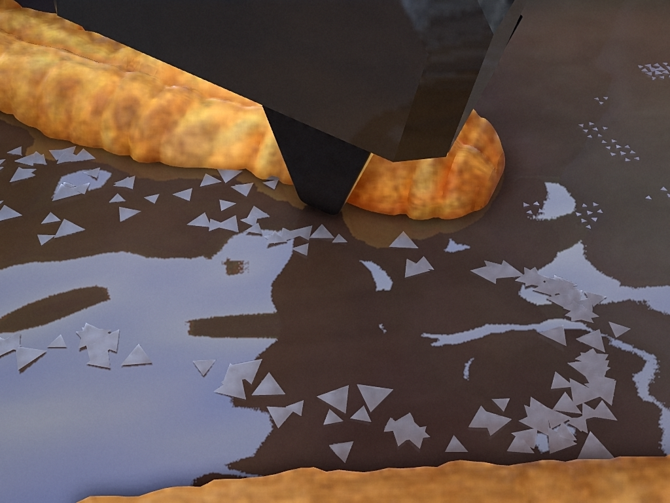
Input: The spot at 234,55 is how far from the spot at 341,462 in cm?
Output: 8.0
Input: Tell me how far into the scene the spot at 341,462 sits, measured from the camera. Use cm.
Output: 14.4
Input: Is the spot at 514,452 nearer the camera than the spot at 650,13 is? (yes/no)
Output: yes
